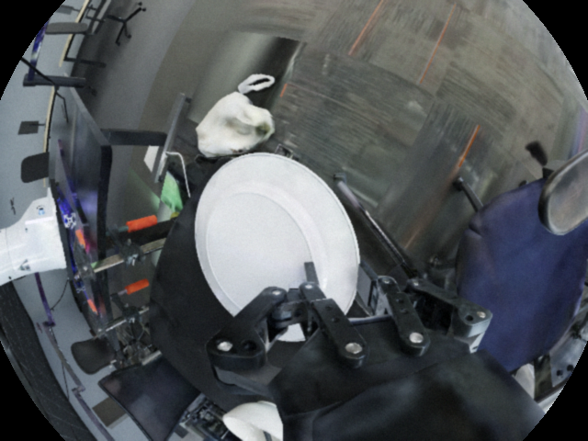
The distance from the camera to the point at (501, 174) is 588 mm.
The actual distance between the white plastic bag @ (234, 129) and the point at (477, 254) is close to 1012 mm.
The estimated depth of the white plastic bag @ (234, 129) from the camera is 931 mm.
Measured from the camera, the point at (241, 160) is 191 mm away.
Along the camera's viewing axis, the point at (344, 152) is 842 mm out.
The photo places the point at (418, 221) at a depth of 774 mm.
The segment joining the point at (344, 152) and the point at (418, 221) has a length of 410 mm.
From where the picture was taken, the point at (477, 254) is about 333 mm away.
